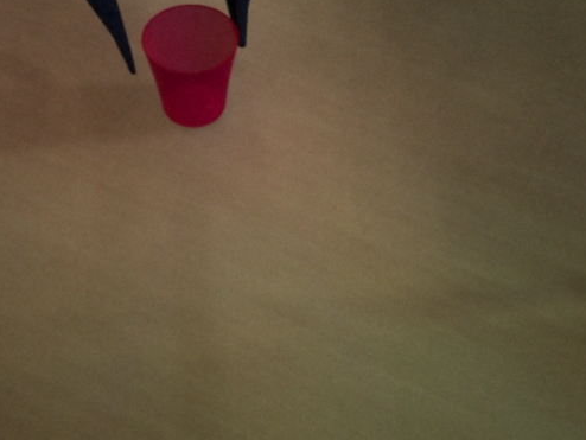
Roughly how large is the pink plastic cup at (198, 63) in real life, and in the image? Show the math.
Actual size ~ 10.0 cm
Endpoints: (179, 6), (217, 119)
Apparent size = sqrt((217 - 179)**2 + (119 - 6)**2) = 119 px
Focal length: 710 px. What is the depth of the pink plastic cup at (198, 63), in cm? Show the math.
Distance = focal length * actual size / apparent size = 710 * 10.0 / 119 = 59.7 cm
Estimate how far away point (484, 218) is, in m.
0.566
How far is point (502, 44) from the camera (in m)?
0.681
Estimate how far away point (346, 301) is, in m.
0.522
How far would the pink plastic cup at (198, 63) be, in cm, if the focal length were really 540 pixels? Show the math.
Distance = focal length * actual size / apparent size = 540 * 10.0 / 119 = 45.4 cm
